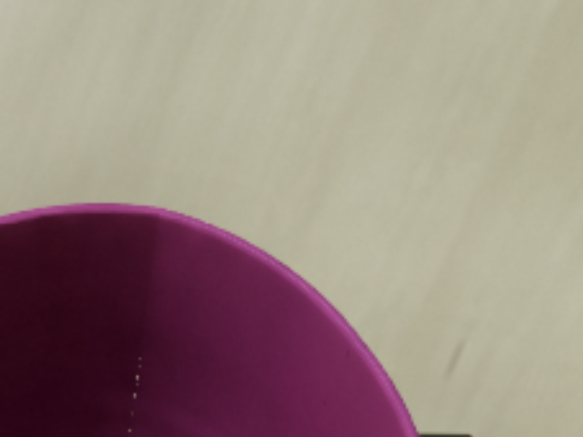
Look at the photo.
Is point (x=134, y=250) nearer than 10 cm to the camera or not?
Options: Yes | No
No
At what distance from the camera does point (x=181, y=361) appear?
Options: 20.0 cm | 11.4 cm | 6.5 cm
20.0 cm
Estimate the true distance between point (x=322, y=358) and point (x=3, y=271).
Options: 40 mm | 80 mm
40 mm
